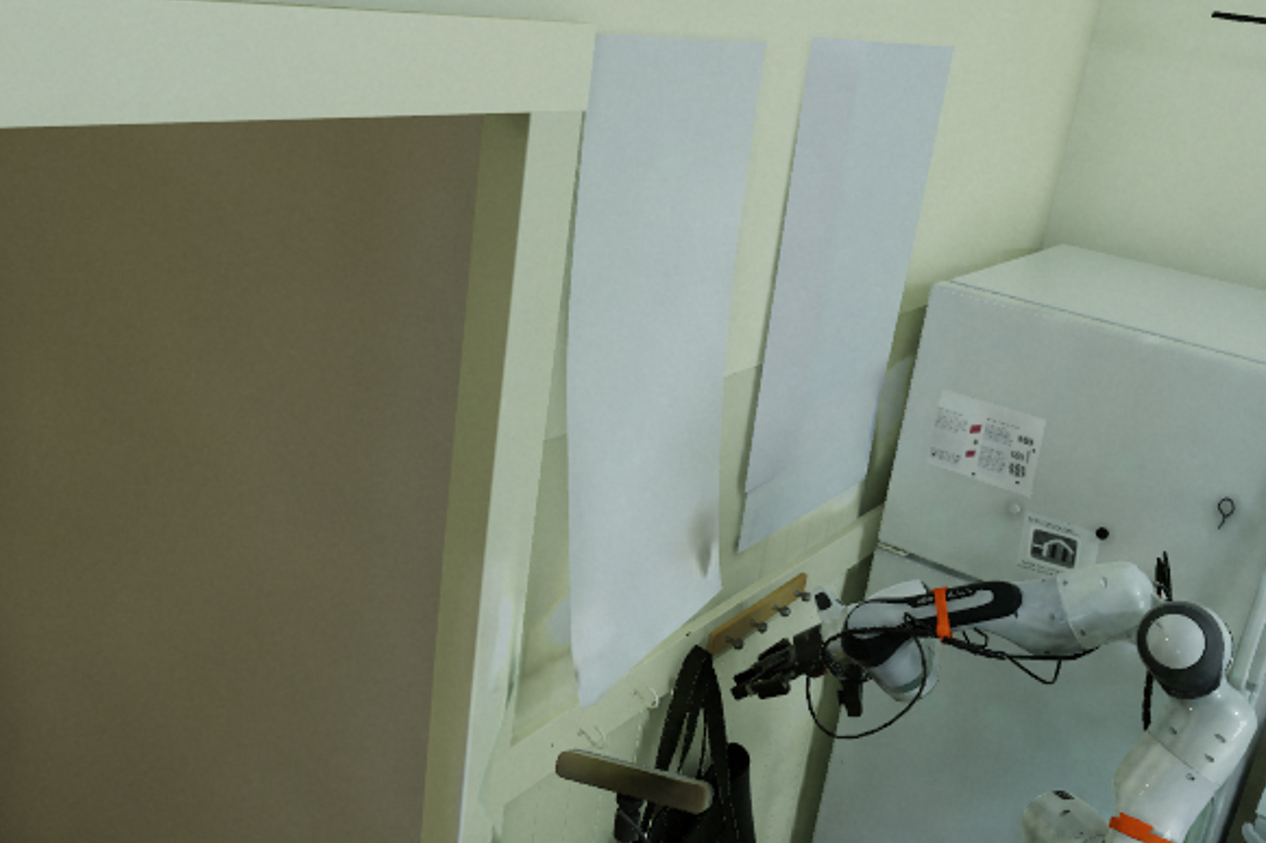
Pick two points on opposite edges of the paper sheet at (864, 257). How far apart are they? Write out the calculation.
Physical size ≈ 83.1 cm
Endpoints: (798, 518), (920, 43)
Size in pixels = √((920 − 798)² + (518 − 43)²) = 490 px
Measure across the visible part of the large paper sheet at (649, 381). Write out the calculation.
Physical size ≈ 82.2 cm
Endpoints: (625, 675), (679, 37)
Size in pixels = √((679 − 625)² + (675 − 37)²) = 640 px
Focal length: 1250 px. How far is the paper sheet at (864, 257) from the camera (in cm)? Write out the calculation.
Distance from the camera = focal length × physical size ÷ size in pixels = 1250 × 83.1 ÷ 490 = 212.0 cm
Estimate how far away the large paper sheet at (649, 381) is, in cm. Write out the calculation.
Distance from the camera = focal length × physical size ÷ size in pixels = 1250 × 82.2 ÷ 640 = 160.5 cm
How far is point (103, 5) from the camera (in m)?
0.883
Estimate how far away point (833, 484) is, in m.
2.314
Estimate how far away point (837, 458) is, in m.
2.295
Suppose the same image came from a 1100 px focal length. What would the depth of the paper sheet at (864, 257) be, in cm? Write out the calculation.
Distance from the camera = focal length × physical size ÷ size in pixels = 1100 × 83.1 ÷ 490 = 186.6 cm
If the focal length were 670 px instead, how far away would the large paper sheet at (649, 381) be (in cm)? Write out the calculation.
Distance from the camera = focal length × physical size ÷ size in pixels = 670 × 82.2 ÷ 640 = 86.1 cm
